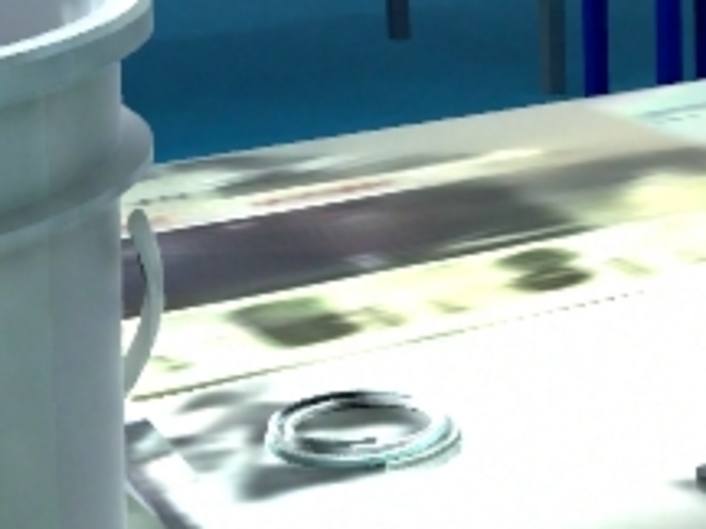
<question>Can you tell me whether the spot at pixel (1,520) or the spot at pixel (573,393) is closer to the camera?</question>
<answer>spot at pixel (1,520)</answer>
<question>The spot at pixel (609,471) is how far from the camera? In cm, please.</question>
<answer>75.3</answer>
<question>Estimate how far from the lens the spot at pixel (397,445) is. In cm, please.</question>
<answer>77.1</answer>
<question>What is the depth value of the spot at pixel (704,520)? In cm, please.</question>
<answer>70.9</answer>
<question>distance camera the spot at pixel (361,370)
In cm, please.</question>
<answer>86.5</answer>
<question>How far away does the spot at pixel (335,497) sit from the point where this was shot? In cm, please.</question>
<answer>74.7</answer>
